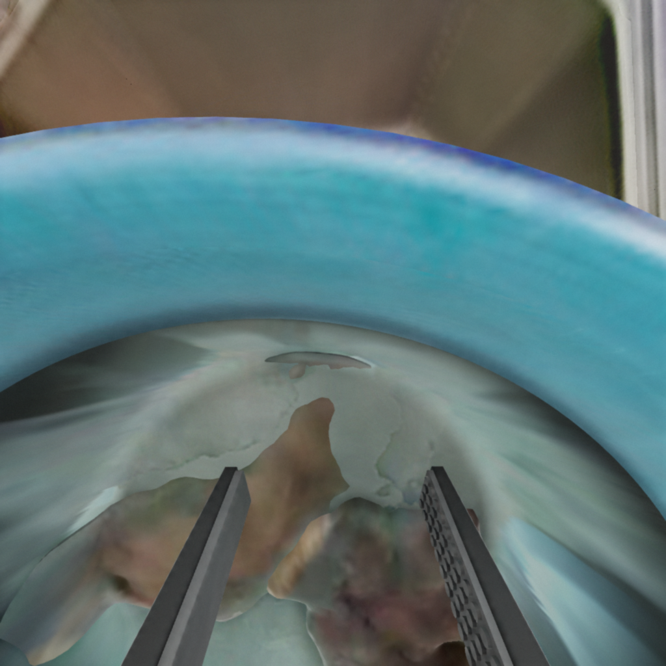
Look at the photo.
### distance camera the spot at pixel column 601, row 491
(in centimeters) Answer in a sentence.
It's roughly 7.3 cm from the lens.

### Between the spot at pixel column 105, row 663 and the spot at pixel column 53, row 44, how much farther out is the latter? (in centimeters) Tell me briefly.
Around 4.0 cm deeper.

### Is the spot at pixel column 486, row 17 set back farther from the camera than the spot at pixel column 493, row 454?
yes

### Could you estimate how far the spot at pixel column 366, row 324 is from the camera? (in centimeters) Tell me briefly.
Somewhere near 6.7 cm.

### How far away from the viewer does the spot at pixel column 571, row 122 sit? (in centimeters) Answer in a sentence.
I'd say 17.7 cm.

